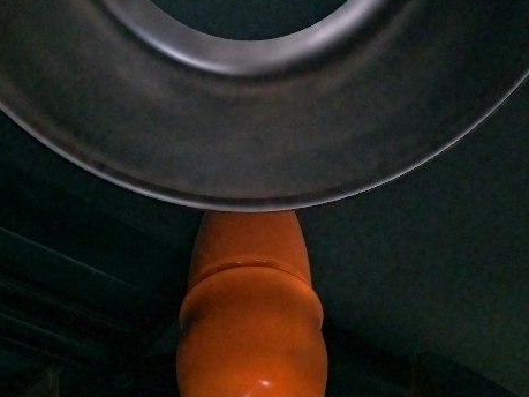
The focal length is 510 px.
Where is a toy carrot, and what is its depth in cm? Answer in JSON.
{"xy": [228, 372], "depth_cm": 11.0}
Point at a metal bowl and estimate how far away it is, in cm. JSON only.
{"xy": [355, 125], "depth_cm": 12.2}
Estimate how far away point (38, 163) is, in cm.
16.0
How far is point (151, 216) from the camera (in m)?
0.173
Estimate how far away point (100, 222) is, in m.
0.178
